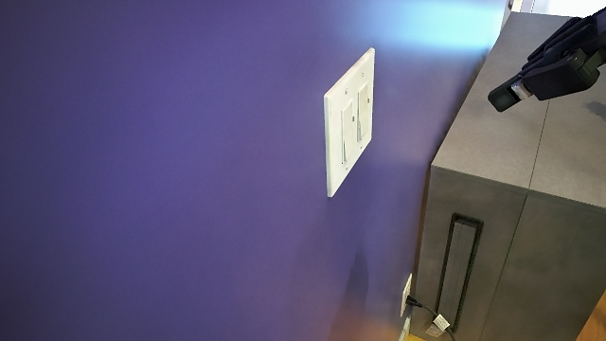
| closer one (the light switch seen at [347, 153], point [67, 81]) | point [67, 81] |
| point [370, 255] or point [49, 152] farther away | point [370, 255] |
| point [463, 293] depth from viewpoint | 1.260 m |
